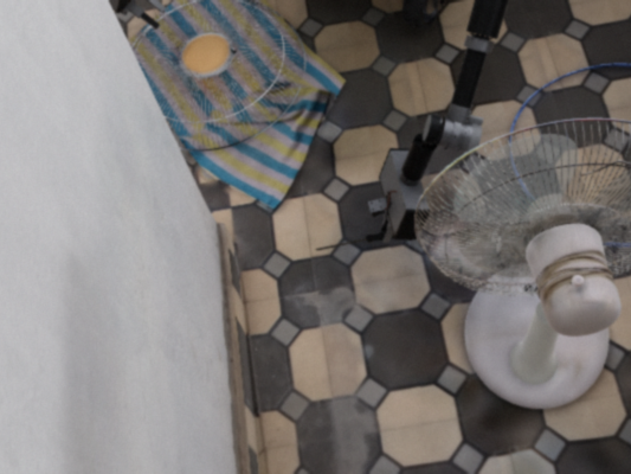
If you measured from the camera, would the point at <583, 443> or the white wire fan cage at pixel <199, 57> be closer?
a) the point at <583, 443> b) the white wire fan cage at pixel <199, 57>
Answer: a
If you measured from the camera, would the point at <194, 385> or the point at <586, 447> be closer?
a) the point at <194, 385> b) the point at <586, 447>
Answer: a
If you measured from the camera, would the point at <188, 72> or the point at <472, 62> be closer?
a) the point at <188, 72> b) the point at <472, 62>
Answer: b
